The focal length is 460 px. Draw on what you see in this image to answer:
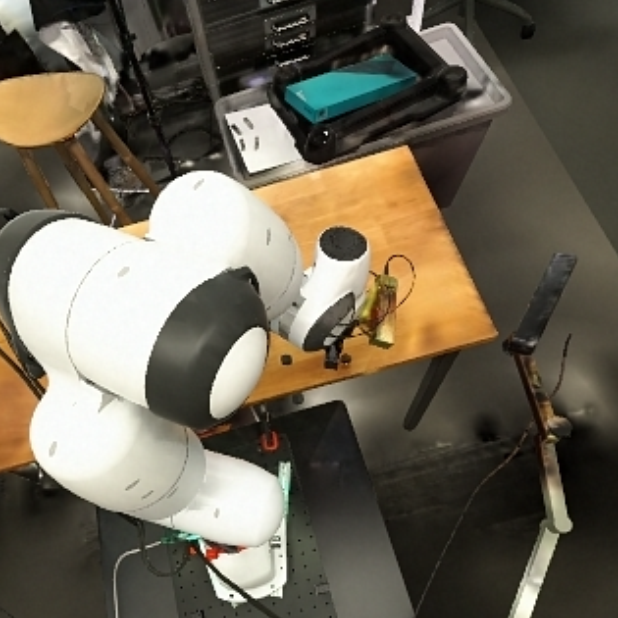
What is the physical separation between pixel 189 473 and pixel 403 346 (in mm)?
723

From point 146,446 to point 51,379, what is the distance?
3.43 inches

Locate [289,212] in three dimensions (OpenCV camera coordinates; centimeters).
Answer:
(-5.7, -23.4, 127.2)

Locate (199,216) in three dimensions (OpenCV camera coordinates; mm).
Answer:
(-82, -64, 352)

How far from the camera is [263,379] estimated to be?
1021 millimetres

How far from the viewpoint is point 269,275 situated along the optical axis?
0.406 m

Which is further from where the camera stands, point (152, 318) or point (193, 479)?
point (193, 479)

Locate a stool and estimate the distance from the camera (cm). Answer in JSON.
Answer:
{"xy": [16, 108], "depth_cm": 151.8}

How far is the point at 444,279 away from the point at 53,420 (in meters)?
0.975

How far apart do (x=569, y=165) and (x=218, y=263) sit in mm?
2429

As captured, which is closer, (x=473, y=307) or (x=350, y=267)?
(x=350, y=267)

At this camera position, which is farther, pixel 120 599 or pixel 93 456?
pixel 120 599

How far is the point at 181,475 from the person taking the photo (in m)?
0.388

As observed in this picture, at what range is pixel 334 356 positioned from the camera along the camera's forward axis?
0.859m

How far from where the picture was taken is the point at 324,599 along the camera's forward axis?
788 mm

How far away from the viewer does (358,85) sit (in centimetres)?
178.4

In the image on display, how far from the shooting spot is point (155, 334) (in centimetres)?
26.8

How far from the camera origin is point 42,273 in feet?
0.963
